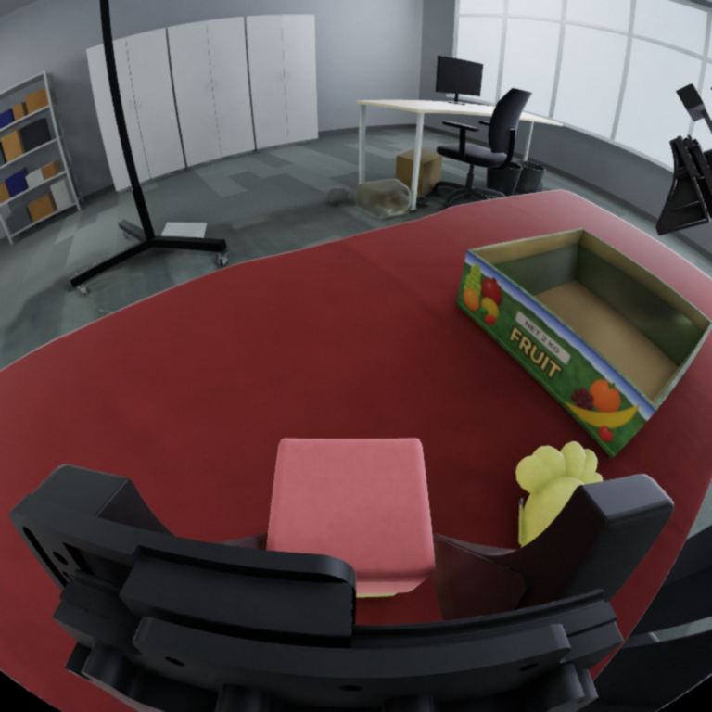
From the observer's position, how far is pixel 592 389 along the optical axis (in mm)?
262

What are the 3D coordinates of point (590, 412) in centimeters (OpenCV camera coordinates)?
(21.3, 5.1, 27.1)

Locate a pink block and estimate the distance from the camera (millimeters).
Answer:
[382,527], 120 millimeters

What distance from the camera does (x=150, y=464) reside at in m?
0.258

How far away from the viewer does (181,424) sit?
0.290m

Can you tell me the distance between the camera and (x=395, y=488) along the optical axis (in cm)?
13.1

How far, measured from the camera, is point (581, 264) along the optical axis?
0.447m

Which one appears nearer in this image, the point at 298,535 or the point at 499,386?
the point at 298,535

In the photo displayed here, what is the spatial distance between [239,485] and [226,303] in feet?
0.790

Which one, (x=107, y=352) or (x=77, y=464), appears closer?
(x=77, y=464)

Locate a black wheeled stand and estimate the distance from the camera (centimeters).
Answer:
(213, 247), 183.0 centimeters

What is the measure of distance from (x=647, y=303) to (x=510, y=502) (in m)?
0.359

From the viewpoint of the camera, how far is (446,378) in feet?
1.080

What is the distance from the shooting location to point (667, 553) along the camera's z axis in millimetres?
184

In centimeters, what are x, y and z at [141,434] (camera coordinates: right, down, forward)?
(-19.7, 7.2, 27.9)

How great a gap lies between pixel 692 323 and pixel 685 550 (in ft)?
1.793

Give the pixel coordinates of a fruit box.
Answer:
(626,321)

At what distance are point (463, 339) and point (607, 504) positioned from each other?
333 millimetres

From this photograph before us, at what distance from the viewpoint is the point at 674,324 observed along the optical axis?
335 mm

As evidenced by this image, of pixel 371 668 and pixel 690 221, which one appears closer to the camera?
pixel 371 668
